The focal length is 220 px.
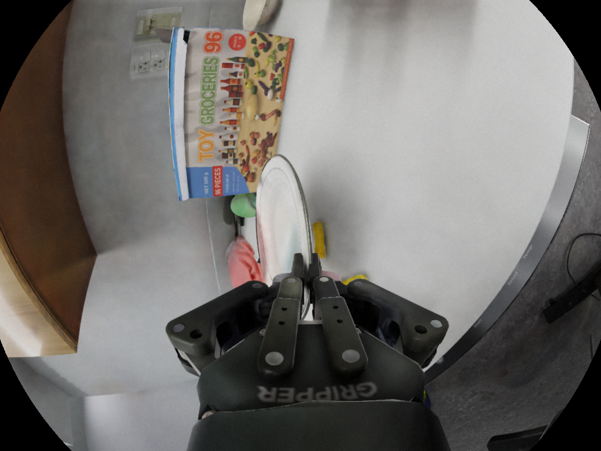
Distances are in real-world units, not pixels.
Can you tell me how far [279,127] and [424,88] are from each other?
0.259 metres

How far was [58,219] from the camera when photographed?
0.913 ft

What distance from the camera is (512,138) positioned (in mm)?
89

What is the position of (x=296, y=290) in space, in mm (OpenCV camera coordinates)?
(-2, 33, 110)

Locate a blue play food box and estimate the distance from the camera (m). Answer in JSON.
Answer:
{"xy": [208, 139], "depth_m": 0.303}

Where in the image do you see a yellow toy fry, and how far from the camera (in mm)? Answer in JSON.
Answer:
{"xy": [318, 246], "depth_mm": 301}

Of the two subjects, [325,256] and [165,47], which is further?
[165,47]

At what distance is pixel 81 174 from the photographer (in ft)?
1.193

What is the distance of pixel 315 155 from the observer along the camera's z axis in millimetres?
284

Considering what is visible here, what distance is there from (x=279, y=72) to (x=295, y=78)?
0.100 feet

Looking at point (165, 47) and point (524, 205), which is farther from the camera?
point (165, 47)

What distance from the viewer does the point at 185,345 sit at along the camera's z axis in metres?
0.071

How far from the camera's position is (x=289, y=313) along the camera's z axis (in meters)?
0.087

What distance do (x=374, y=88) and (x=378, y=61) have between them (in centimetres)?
2.9

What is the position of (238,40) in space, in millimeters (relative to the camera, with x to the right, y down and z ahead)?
(-87, -261, 228)

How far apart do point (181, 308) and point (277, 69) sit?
85.0 centimetres

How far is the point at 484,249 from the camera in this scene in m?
0.123

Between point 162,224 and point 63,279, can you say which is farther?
point 162,224

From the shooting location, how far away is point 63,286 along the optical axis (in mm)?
256
